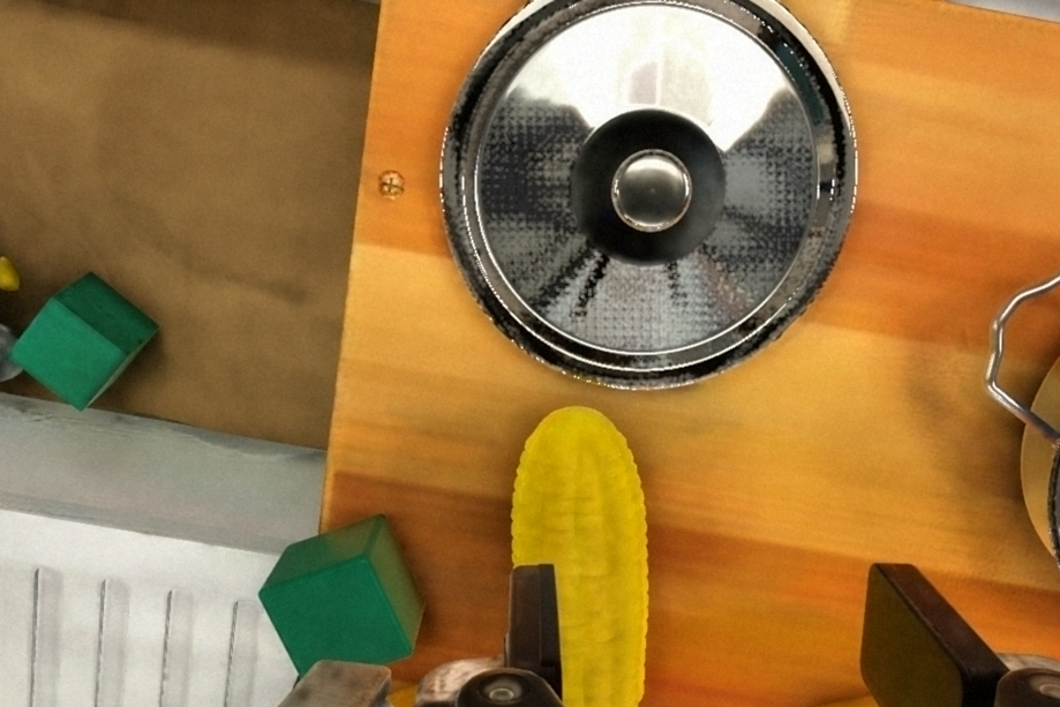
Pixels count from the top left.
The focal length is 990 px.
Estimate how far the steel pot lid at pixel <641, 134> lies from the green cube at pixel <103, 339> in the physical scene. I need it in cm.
It comes to 19.5 centimeters.
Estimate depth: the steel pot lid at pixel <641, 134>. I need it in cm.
23.0 centimeters or so.
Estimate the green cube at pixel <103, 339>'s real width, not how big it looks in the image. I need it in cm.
The green cube at pixel <103, 339>: about 3.4 centimeters.
